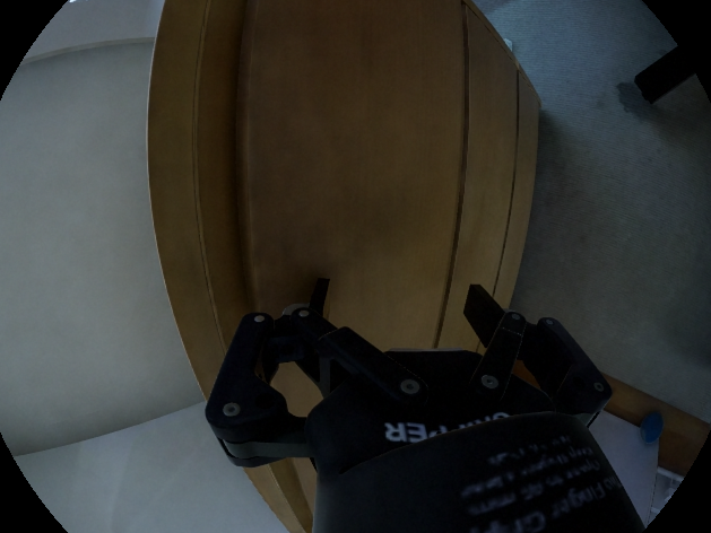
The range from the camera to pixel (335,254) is 15.9 centimetres.
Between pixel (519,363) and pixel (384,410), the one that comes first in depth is pixel (384,410).
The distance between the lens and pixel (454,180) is 23.7 centimetres.
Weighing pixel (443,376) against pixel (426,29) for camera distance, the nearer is pixel (443,376).
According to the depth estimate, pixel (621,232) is 44.2 centimetres from the camera.
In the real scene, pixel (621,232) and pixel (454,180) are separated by 61.2 centimetres, point to point.
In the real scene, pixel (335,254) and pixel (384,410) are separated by 10.4 centimetres, point to point.
